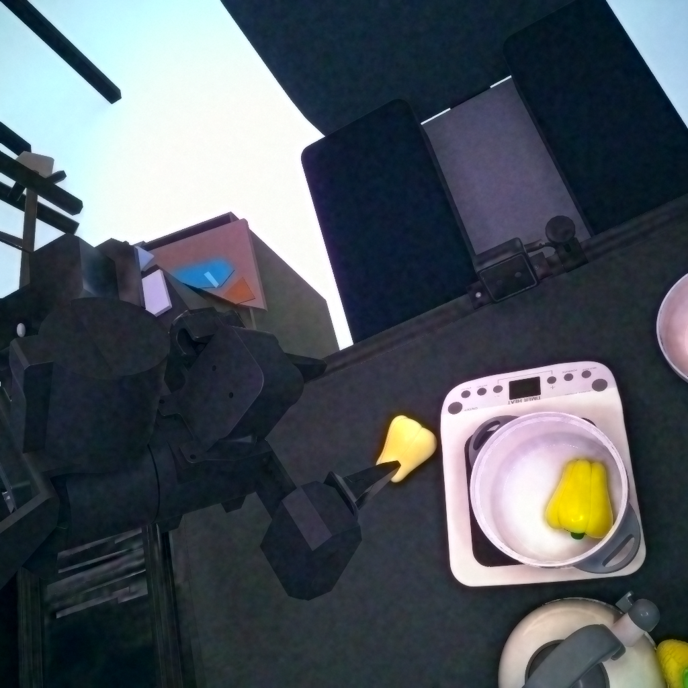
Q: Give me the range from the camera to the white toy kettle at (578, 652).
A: 508 mm
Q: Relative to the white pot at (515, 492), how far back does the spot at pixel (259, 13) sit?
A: 373 mm
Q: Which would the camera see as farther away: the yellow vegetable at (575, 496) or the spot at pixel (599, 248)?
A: the spot at pixel (599, 248)
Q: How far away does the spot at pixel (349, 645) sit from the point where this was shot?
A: 702 mm
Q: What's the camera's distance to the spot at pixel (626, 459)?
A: 626 mm
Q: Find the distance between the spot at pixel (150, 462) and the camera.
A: 406 mm
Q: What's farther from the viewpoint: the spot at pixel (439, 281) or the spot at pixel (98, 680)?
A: the spot at pixel (439, 281)
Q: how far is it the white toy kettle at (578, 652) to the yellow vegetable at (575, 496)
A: 129 mm
